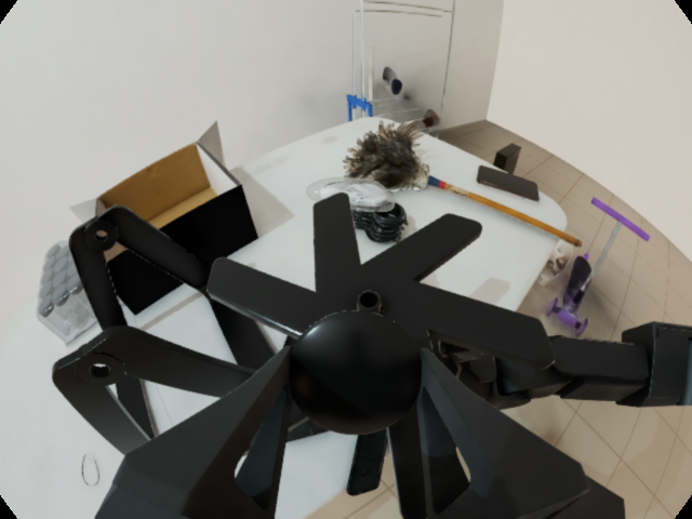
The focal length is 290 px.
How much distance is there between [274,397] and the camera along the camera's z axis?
0.081 meters

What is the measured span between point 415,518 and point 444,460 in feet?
0.211

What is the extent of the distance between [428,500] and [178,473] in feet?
0.267

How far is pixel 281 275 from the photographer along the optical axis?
471 millimetres

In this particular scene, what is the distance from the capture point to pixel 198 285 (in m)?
0.422

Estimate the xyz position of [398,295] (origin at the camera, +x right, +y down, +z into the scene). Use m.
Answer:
(0.035, 0.024, 0.192)

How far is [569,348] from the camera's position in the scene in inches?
9.19

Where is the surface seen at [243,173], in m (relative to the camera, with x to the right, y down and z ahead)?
(-0.268, -0.226, 0.702)

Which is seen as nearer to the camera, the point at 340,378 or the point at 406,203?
the point at 340,378

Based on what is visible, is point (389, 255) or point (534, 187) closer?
point (389, 255)

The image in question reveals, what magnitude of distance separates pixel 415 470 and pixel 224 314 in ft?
1.212

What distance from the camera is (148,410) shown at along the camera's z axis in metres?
0.309

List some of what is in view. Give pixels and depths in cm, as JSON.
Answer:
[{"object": "feather duster", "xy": [385, 146], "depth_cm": 58.9}, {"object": "black round cap", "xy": [343, 393], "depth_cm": 9.6}]

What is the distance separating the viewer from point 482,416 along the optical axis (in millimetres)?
58

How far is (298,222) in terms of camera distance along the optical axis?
559mm

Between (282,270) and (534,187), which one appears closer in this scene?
(282,270)

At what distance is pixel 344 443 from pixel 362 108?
1.504 meters

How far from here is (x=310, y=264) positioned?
48.5 cm
